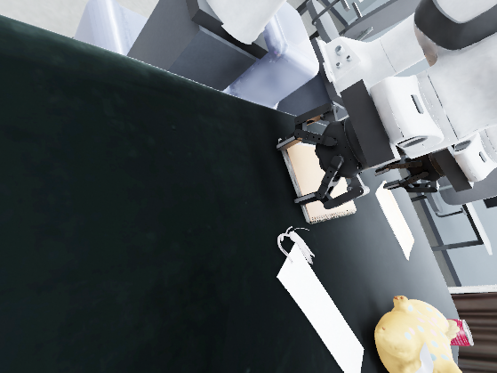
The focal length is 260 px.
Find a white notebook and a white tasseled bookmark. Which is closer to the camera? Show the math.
White notebook: pixel (400, 227), depth ≈ 77.6 cm
White tasseled bookmark: pixel (338, 337), depth ≈ 37.2 cm
Compare the depths: 37.2 < 77.6
Answer: white tasseled bookmark
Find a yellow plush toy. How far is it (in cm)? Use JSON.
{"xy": [401, 329], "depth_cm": 38.7}
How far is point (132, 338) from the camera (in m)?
0.194
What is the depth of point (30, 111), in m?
0.198
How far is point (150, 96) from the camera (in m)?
0.285
